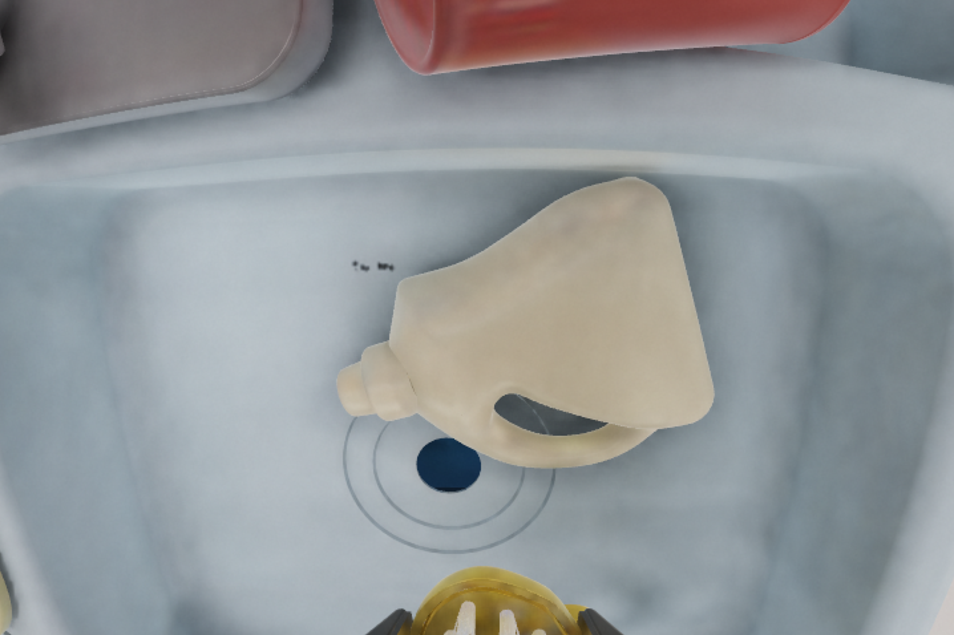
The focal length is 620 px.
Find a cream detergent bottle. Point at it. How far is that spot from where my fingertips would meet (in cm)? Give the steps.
Where the fingertips would meet: at (488, 624), depth ~ 11.0 cm
Cream detergent bottle: at (500, 318), depth ~ 12.8 cm
Forward = object depth - fingertip depth = 12.8 - 11.0 = 1.8 cm
Right of the fingertips ~ 0.2 cm
Down from the fingertips ~ -6.0 cm
Distance = sqrt(forward**2 + right**2 + down**2) = sqrt(1.8**2 + 0.2**2 + (-6.0)**2) = 6.3 cm
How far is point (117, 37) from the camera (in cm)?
6.7
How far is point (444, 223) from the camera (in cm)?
15.0
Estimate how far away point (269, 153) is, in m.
0.090
